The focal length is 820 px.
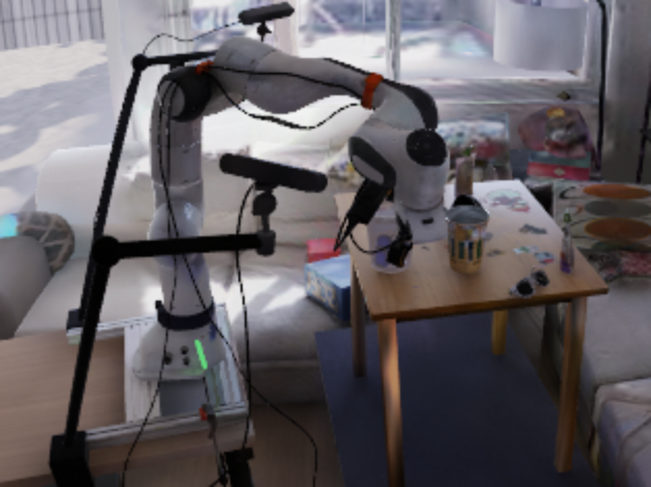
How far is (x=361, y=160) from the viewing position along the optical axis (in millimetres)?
1361

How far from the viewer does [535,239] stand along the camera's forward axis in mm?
1845

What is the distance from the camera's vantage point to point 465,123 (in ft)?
10.26

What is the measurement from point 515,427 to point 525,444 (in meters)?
0.07

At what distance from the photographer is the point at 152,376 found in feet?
5.96

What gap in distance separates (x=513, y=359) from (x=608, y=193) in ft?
2.88

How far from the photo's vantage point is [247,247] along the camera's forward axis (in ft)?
3.99

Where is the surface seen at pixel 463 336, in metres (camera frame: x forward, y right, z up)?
(2.459, 0.419, -0.284)

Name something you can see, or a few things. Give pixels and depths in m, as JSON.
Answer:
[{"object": "arc lamp", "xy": [519, 21], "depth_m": 2.921}, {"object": "patterned cushion", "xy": [639, 212], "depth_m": 2.780}]

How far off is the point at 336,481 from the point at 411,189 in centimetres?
141.8

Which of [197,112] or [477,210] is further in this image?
[477,210]

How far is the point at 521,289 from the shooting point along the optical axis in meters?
1.62

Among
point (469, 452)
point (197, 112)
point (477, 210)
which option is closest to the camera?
point (197, 112)

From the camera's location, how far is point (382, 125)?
135.7cm

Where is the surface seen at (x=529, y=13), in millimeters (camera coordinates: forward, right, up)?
(2884, 724, 861)

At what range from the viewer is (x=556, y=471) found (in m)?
1.89

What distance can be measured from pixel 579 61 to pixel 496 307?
1.68 meters
